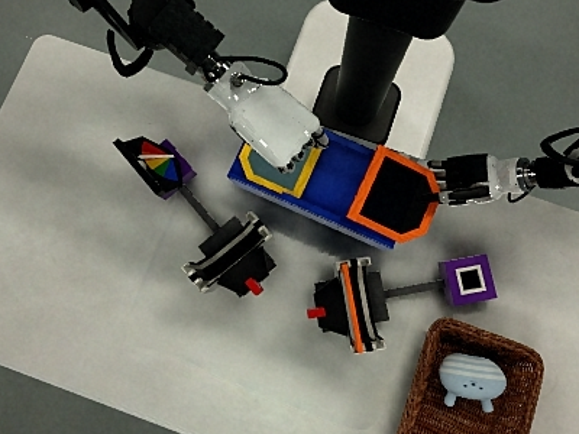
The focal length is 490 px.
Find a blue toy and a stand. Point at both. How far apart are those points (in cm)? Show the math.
Blue toy: pixel (471, 375), depth ≈ 79.9 cm
Stand: pixel (248, 262), depth ≈ 75.0 cm
Difference in the image plane ≈ 40.4 cm
Depth difference = 79.9 − 75.0 = 4.9 cm
Total distance = √(difference in the image plane² + depth difference²) = √(40.4² + 4.9²) = 40.7 cm
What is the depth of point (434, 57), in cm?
154.8
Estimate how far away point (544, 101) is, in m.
1.788
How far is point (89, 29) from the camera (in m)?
1.828
